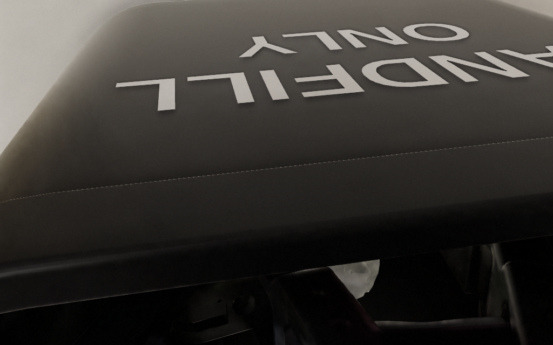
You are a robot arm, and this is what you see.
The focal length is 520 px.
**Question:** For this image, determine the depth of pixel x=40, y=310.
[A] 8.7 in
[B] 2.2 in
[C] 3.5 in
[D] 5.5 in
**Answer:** [D]

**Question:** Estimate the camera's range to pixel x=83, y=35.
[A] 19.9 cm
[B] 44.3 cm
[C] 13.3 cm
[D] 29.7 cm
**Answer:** [A]

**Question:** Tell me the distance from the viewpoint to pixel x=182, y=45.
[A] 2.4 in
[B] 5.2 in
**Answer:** [B]

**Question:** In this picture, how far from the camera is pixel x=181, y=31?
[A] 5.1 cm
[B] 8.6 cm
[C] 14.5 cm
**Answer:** [C]

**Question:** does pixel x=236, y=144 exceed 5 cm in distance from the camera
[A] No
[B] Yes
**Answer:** [B]

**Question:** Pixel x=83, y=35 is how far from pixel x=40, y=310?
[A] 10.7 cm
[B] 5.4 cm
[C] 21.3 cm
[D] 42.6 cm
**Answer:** [A]

